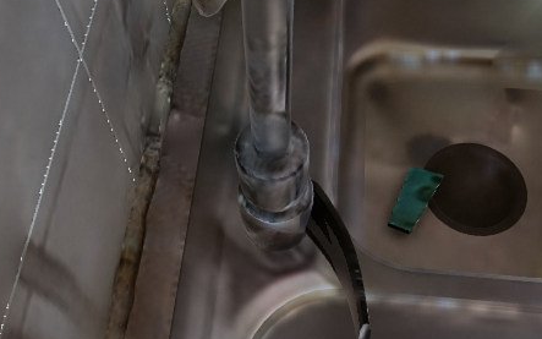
How far does the camera sit from the point at (189,131)?
(A) 22.5 cm
(B) 48.6 cm
B
Under 46 cm from the camera, the metal tap near (268,145)?
(A) No
(B) Yes
B
What's the depth of the dark tap lever near (330,229) in this frame?
(A) 22.1 cm
(B) 69.6 cm
(C) 123.5 cm
(D) 39.2 cm
D
Please compute the straight-line distance between the point at (530,309) and the metal tap near (268,145).
(A) 9.0 cm
(B) 21.9 cm
(C) 14.0 cm
B
closest to cam between the point at (92,198) and the green rectangular block near (426,184)?
(A) the green rectangular block near (426,184)
(B) the point at (92,198)
B
What is the true 3D distance from the green rectangular block near (426,184) to the dark tap lever near (330,229)?
(A) 2.9 cm
(B) 27.1 cm
(C) 6.1 cm
(D) 12.8 cm
B
How far is the point at (530,309) from me, looking through this camera?
(A) 29.5 cm
(B) 14.2 cm
(C) 42.6 cm
(D) 20.5 cm
C
